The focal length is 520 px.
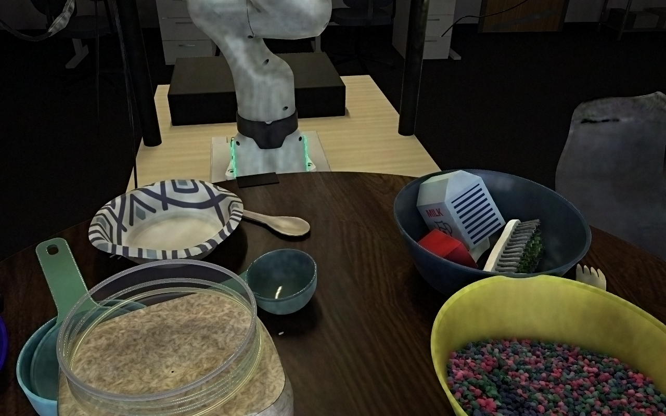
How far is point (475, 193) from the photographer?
0.495 meters

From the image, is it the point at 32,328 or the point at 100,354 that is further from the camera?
the point at 32,328

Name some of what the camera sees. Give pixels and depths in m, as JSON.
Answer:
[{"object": "wooden spoon", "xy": [283, 222], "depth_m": 0.571}, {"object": "light blue box", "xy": [469, 212], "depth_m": 0.490}, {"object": "teal utensil", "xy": [272, 281], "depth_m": 0.479}]

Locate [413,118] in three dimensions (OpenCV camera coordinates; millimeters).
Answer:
(211, -234, 1353)

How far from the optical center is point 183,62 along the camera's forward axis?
1599 millimetres

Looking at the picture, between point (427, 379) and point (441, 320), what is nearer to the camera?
point (441, 320)

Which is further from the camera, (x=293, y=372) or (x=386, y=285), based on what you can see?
(x=386, y=285)

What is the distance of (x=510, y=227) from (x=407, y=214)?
9.9cm

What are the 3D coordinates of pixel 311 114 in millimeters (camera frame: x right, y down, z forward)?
(-60, -264, 1465)

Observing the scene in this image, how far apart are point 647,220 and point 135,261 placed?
5.593ft

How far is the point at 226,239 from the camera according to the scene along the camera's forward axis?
1.801 feet

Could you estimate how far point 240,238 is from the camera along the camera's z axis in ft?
1.807

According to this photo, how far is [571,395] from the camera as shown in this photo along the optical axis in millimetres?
352

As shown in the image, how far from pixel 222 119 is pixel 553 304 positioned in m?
1.169

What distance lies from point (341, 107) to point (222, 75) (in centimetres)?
35.9

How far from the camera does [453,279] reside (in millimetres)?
431

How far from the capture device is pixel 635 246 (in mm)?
547

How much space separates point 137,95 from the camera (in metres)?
1.231
